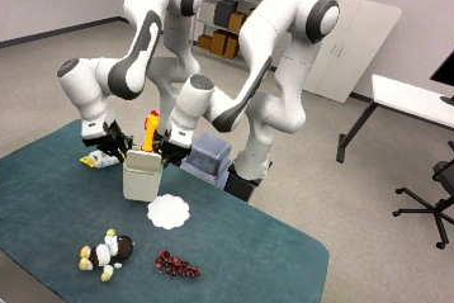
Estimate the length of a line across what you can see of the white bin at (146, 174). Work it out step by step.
Real size ≈ 13.2 cm
Edges: (123, 170), (161, 178)
Size in pixels = √((161 − 123)² + (178 − 170)²) = 39 px
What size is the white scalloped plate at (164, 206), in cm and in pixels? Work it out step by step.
Real size ≈ 15.3 cm
Edges: (149, 211), (187, 211)
Size in pixels = 187 − 149 = 38 px
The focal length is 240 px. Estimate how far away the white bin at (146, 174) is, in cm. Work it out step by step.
Distance = focal length × real size ÷ size in pixels = 240 × 13.2 ÷ 39 = 81.2 cm
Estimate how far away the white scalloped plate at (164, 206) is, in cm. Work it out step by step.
Distance = focal length × real size ÷ size in pixels = 240 × 15.3 ÷ 38 = 96.6 cm
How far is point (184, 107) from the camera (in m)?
0.66
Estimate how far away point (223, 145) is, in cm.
132.8
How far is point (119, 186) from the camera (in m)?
1.03
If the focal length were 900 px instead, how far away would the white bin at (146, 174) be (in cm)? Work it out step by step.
Distance = focal length × real size ÷ size in pixels = 900 × 13.2 ÷ 39 = 304.6 cm
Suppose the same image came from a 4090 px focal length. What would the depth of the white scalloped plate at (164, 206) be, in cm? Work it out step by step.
Distance = focal length × real size ÷ size in pixels = 4090 × 15.3 ÷ 38 = 1646.8 cm
